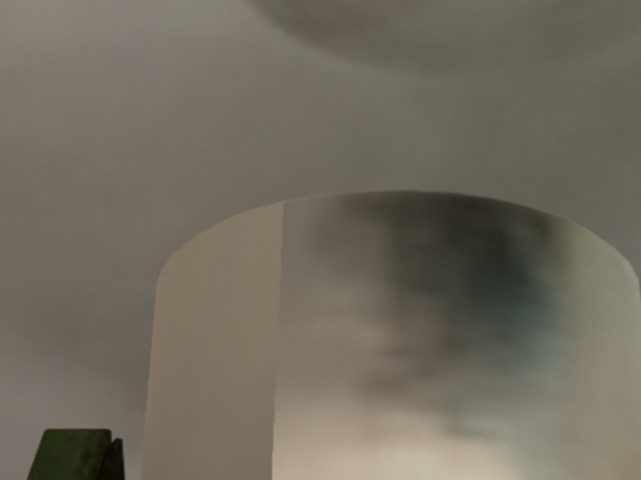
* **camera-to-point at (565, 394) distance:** 14.6cm
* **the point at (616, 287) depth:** 15.9cm
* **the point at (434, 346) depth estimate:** 14.4cm
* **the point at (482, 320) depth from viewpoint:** 14.6cm
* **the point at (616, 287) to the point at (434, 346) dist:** 2.6cm
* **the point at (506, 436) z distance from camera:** 14.1cm
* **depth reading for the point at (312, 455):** 14.0cm
